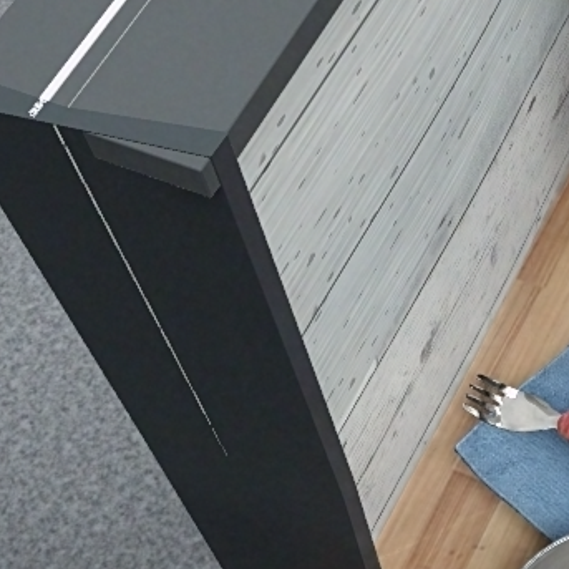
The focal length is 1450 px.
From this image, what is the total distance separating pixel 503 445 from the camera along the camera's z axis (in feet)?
2.479

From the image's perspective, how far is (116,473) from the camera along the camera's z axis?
1.495m

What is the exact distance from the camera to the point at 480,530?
0.741 m

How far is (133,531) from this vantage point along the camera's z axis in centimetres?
145.5

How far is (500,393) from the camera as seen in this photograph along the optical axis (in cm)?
78.0

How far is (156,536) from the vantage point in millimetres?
1447

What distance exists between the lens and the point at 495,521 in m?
0.742

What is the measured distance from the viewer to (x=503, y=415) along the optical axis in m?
0.764

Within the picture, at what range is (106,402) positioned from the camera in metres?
1.544

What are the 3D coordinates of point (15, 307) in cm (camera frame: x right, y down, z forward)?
(-29.9, 2.6, 163.5)
